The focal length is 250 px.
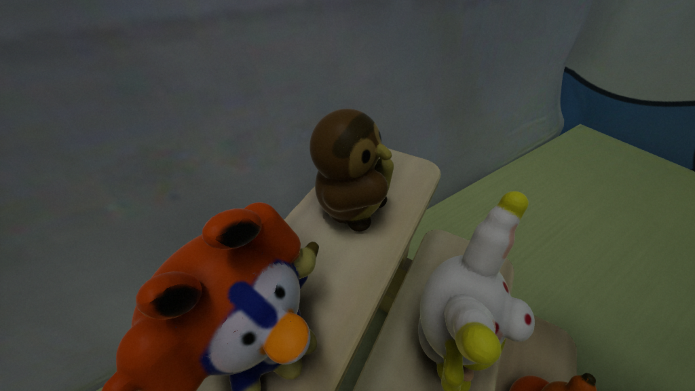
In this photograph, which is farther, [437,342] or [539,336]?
[539,336]

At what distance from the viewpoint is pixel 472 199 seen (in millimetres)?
300

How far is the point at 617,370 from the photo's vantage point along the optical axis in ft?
0.599

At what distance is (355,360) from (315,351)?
150mm

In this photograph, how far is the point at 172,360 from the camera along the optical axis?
0.135ft

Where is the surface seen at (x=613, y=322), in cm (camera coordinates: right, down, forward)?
(21.7, 10.4, 20.3)

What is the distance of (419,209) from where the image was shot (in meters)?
0.108

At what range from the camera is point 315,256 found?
0.068 m

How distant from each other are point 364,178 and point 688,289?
33.1 centimetres

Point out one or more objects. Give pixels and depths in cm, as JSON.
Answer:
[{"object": "brown owl figurine", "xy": [341, 185], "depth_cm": 8.6}]

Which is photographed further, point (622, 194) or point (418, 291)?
point (622, 194)

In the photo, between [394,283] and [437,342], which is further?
[394,283]

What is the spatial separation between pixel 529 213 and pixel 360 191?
0.922 ft

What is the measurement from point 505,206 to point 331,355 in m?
0.070

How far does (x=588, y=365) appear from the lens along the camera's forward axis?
18.6 centimetres

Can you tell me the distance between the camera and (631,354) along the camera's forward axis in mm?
189

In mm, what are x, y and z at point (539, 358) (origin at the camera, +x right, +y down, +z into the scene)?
(118, 100, 153)

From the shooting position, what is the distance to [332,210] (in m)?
0.094
